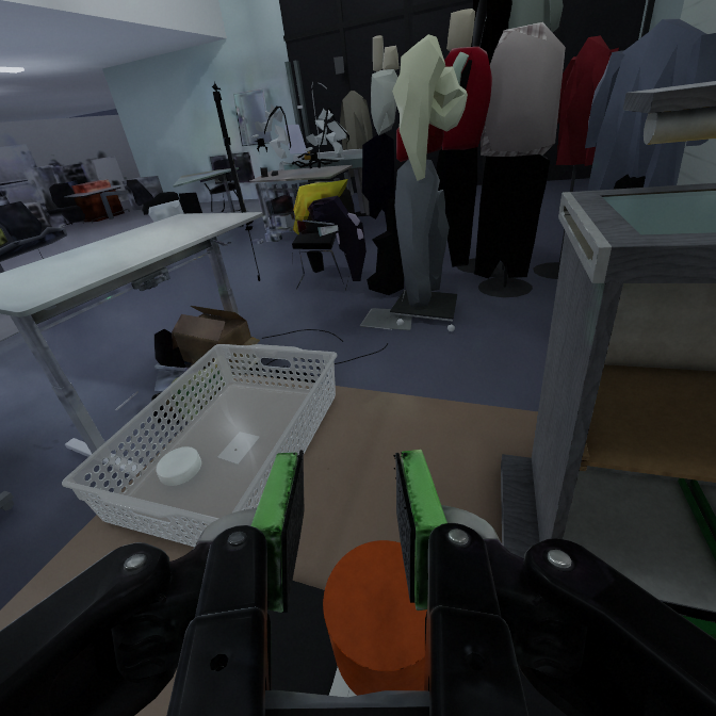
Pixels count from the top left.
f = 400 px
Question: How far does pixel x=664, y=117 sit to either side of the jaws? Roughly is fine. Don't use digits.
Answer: seventeen centimetres to the right

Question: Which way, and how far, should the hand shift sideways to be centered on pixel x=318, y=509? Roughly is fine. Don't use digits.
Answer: three centimetres to the left

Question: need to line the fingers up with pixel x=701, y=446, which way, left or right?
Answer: right

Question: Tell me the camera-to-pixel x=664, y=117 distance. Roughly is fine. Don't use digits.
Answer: twenty-two centimetres

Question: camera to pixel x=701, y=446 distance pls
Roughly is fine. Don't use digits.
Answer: twenty-six centimetres

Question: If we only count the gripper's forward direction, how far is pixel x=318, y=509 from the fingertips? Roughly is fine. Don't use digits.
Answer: twenty-seven centimetres

